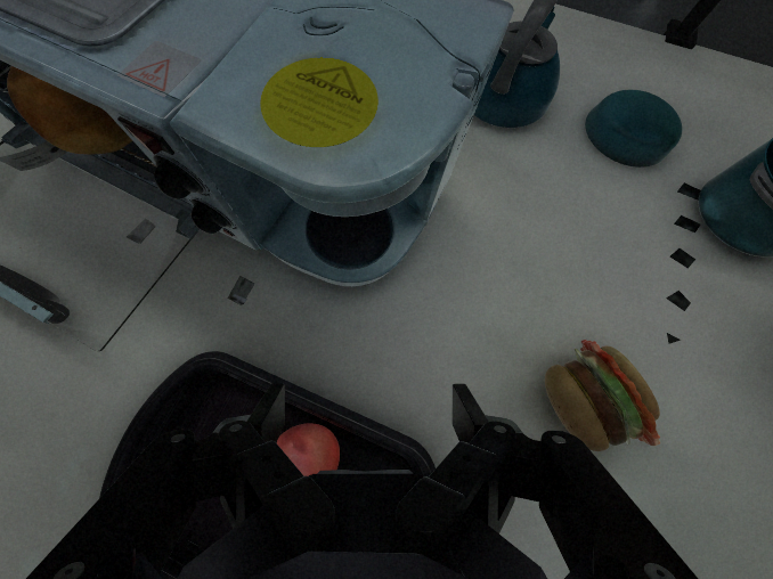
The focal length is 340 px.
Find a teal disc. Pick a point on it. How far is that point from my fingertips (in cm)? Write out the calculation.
Where the fingertips would meet: pixel (368, 393), depth ≈ 18.3 cm
Teal disc: pixel (637, 143), depth ≈ 40.6 cm
Forward = object depth - fingertip depth = 40.6 - 18.3 = 22.3 cm
Right of the fingertips ≈ 31.6 cm
Down from the fingertips ≈ -20.2 cm
Total distance = √(forward² + right² + down²) = √(22.3² + 31.6² + (-20.2)²) = 43.6 cm
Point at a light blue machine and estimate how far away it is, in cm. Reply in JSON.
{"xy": [214, 86], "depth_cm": 18.4}
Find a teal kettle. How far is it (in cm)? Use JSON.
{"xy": [515, 100], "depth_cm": 41.1}
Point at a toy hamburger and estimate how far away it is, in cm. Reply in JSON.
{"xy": [603, 400], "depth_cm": 25.7}
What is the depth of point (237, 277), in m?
0.358
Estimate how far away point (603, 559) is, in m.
0.076
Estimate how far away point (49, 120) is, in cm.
25.6
